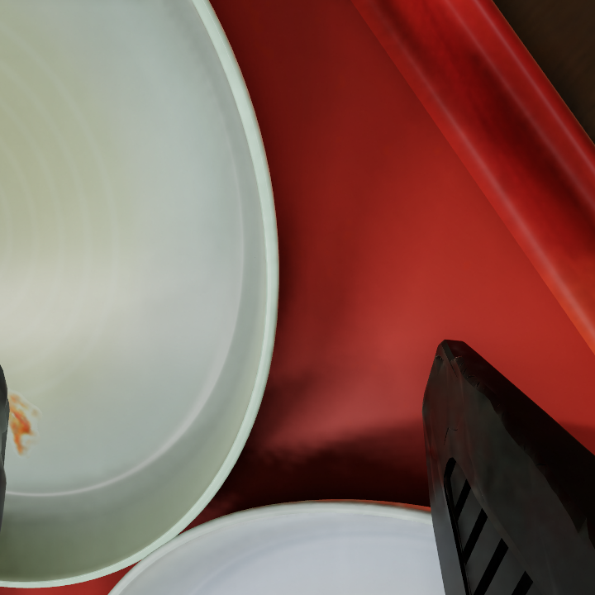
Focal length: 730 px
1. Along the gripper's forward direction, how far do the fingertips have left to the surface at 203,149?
58 mm
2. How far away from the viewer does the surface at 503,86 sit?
109 mm
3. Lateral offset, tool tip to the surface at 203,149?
3 mm left
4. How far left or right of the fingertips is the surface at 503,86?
43 mm right
